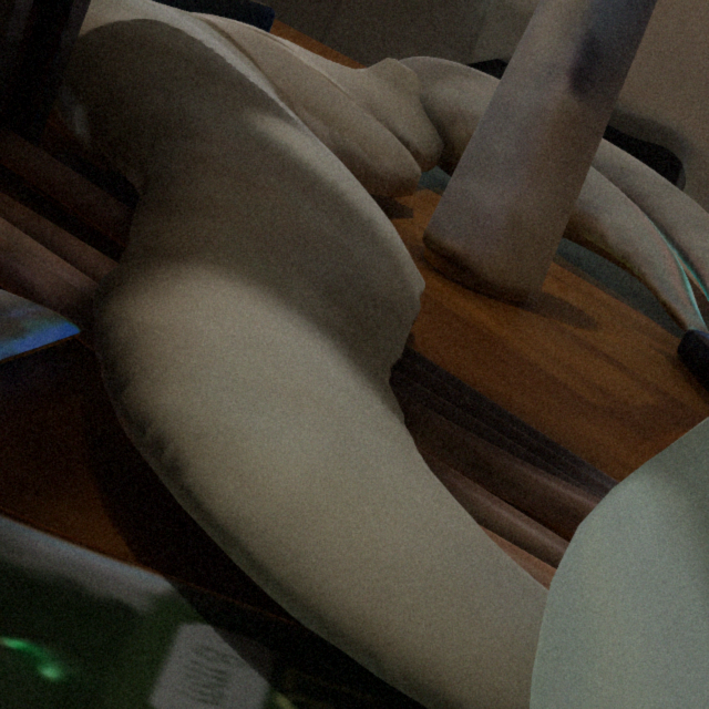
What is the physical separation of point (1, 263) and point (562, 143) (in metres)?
0.225

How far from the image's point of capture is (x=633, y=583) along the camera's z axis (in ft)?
0.355

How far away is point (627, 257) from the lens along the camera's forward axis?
1.764ft

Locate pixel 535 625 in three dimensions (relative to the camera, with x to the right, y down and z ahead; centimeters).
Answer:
(2.5, 3.7, 17.0)

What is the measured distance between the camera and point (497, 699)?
0.521 feet

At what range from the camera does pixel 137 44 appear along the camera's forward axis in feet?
1.209

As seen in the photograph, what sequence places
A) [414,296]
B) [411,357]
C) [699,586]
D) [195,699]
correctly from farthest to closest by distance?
[414,296] → [411,357] → [195,699] → [699,586]

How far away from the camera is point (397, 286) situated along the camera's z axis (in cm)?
32.5

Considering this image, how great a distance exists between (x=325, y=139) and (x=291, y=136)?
0.109 metres

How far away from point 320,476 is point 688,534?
8.4cm

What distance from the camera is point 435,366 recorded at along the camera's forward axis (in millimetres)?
312

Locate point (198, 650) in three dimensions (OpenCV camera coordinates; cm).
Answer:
(-2.1, 4.1, 17.0)

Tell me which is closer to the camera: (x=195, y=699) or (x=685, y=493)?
(x=685, y=493)

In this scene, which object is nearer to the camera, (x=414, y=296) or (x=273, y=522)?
(x=273, y=522)

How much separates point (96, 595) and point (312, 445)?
0.040 metres

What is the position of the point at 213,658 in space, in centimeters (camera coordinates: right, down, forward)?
(-1.9, 4.2, 17.0)

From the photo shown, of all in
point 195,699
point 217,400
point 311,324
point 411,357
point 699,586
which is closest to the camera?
point 699,586

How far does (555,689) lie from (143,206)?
208 millimetres

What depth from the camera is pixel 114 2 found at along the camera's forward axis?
1.323 feet

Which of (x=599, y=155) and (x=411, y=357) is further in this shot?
(x=599, y=155)

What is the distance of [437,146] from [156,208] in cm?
32.8

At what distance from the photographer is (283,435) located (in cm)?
19.3

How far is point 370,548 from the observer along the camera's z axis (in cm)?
17.3
